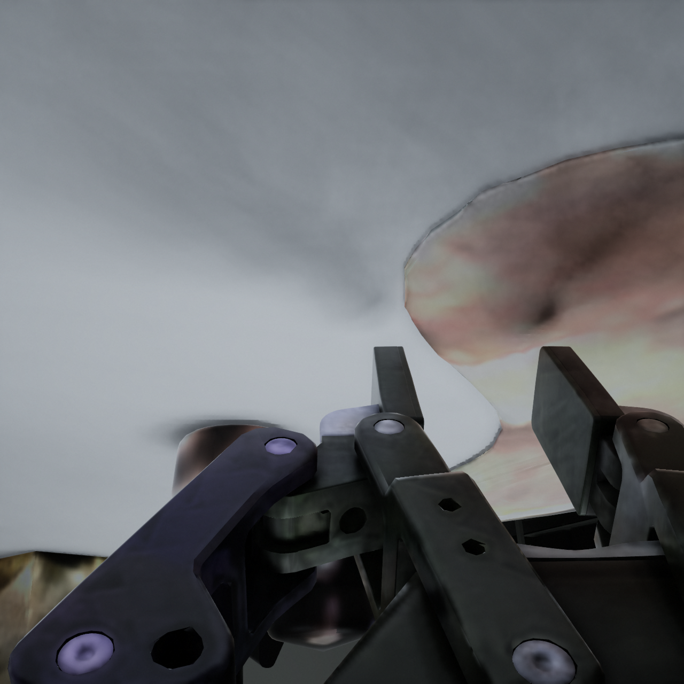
In the depth comparison of the spot at pixel (529, 564) and the spot at pixel (631, 331), the closer one is the spot at pixel (529, 564).
In the depth comparison of the spot at pixel (658, 243) and the spot at pixel (500, 634), the closer one is the spot at pixel (500, 634).
In the depth comparison of the spot at pixel (626, 522) and the spot at pixel (215, 627), the closer one is the spot at pixel (215, 627).
The spot at pixel (631, 331) and the spot at pixel (500, 634) are 4.9 in apart.
The distance from the spot at pixel (529, 564) to the spot at pixel (215, 627) is 1.4 in.
The spot at pixel (658, 243) lies at a distance from the spot at pixel (626, 522) of about 2.4 in.
The spot at pixel (411, 654) sits 3.2 in from the camera.
